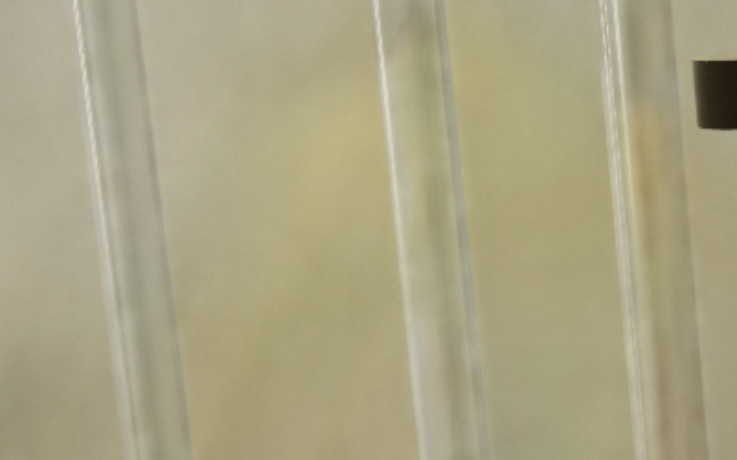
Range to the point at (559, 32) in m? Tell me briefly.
Depth: 1.38 metres.
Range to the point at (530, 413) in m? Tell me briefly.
Depth: 1.43 metres.
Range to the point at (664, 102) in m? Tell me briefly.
Depth: 1.38 metres.
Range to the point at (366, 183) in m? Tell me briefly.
Depth: 1.42 metres.
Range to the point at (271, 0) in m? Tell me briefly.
Depth: 1.41 metres.
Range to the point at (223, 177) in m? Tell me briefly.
Depth: 1.43 metres.
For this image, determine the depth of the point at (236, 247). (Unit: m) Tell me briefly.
It's about 1.44 metres away.
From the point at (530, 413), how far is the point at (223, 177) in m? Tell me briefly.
My estimate is 0.26 metres.
